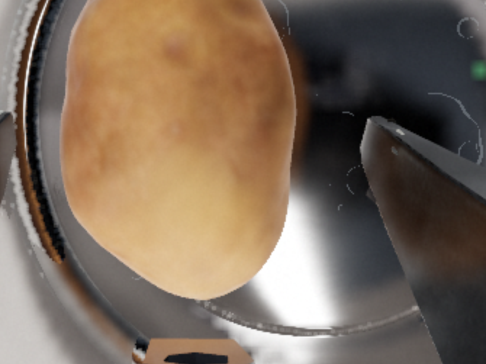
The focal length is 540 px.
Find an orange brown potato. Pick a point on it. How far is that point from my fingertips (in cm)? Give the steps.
Where the fingertips would meet: at (189, 135), depth ≈ 13.6 cm
Orange brown potato: at (177, 74), depth ≈ 11.9 cm
Forward = object depth - fingertip depth = 11.9 - 13.6 = -1.7 cm
Right of the fingertips ≈ -0.2 cm
Down from the fingertips ≈ -1.4 cm
Straight-line distance = sqrt(forward^2 + right^2 + down^2) = sqrt((-1.7)^2 + (-0.2)^2 + (-1.4)^2) = 2.2 cm
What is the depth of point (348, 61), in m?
0.158
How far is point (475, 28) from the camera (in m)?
0.151
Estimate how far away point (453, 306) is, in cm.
9.9
